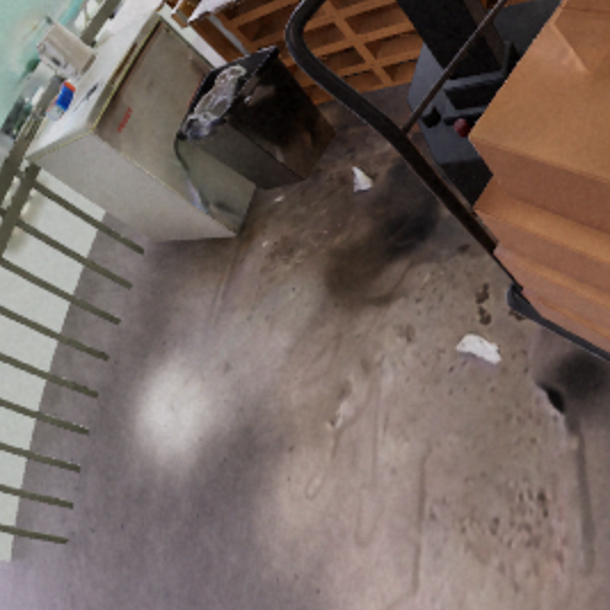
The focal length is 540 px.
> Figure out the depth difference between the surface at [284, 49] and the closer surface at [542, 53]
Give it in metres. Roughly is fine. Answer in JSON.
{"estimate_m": 1.5}
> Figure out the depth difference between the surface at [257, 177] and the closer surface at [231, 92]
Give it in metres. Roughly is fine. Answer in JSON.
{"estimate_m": 0.3}
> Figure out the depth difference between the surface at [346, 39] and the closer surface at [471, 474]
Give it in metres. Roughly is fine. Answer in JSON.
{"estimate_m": 0.6}
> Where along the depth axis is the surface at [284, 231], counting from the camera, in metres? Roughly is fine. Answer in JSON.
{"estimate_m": 2.1}
